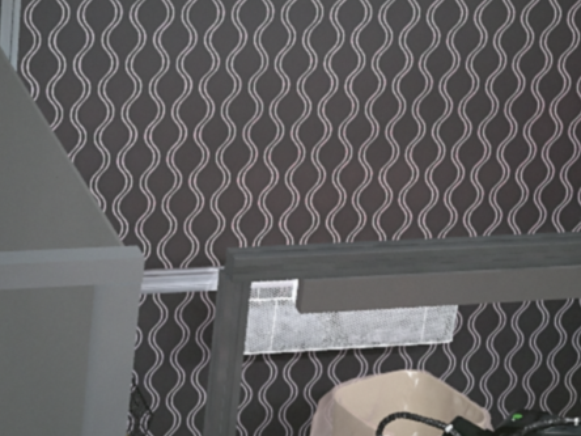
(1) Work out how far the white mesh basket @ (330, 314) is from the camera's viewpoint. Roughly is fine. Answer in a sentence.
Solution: The camera is 4.0 m from the white mesh basket @ (330, 314).
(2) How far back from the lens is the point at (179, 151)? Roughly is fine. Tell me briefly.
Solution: Estimated at 3.8 m.
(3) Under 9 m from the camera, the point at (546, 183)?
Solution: yes
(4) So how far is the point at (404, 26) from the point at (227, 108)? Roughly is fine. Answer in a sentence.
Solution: They're about 0.3 m apart.
